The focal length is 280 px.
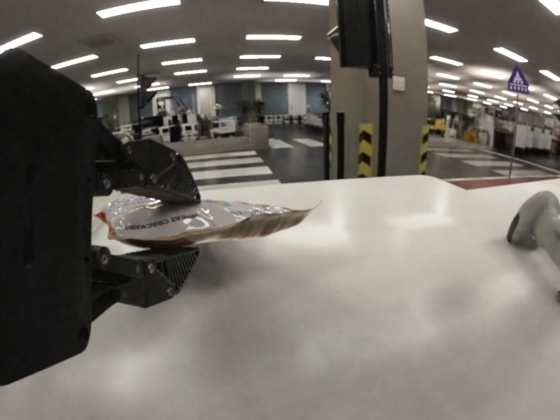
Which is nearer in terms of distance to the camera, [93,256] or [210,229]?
[93,256]

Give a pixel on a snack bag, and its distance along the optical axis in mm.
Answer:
(140, 222), 156 mm

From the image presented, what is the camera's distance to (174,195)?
15.9cm

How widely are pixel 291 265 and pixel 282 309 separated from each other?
0.240 feet

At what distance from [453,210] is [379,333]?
343 millimetres

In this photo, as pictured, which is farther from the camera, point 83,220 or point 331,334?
point 331,334

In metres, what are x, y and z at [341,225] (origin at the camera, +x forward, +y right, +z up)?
(0.394, 0.087, -0.021)

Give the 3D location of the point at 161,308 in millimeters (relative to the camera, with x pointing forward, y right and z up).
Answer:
(228, -106, -89)

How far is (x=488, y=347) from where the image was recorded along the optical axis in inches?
6.21

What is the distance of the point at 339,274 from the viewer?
10.87 inches

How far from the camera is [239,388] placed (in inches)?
6.04

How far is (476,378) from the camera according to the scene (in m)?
0.136

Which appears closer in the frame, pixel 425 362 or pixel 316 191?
pixel 425 362

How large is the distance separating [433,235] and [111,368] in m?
0.389

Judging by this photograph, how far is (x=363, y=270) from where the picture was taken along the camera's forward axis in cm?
28.0

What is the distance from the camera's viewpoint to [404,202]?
47.6 cm

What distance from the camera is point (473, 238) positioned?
328 mm

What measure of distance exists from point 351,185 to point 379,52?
1.142 m
